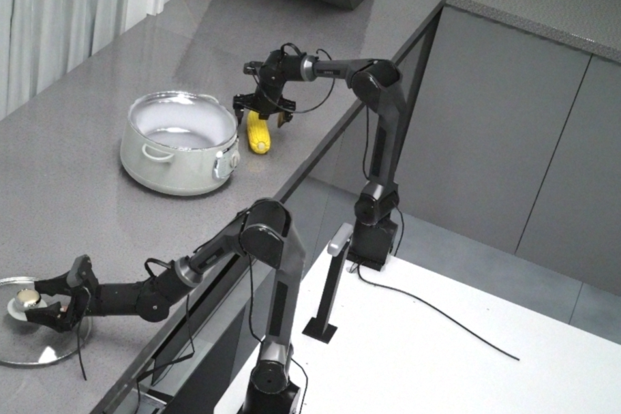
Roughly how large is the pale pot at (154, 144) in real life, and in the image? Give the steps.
Physical span ≈ 24.6 cm
Edges: (122, 137), (237, 150)
Apparent span = √((237 − 122)² + (150 − 137)²) = 116 px
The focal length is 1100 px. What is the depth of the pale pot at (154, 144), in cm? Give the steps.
Depth = focal length × physical span / apparent span = 1100 × 24.6 / 116 = 233.3 cm
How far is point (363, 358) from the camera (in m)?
2.21
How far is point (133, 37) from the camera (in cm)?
291.5
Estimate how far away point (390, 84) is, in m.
2.26
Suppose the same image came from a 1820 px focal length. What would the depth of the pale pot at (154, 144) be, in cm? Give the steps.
Depth = focal length × physical span / apparent span = 1820 × 24.6 / 116 = 386.0 cm
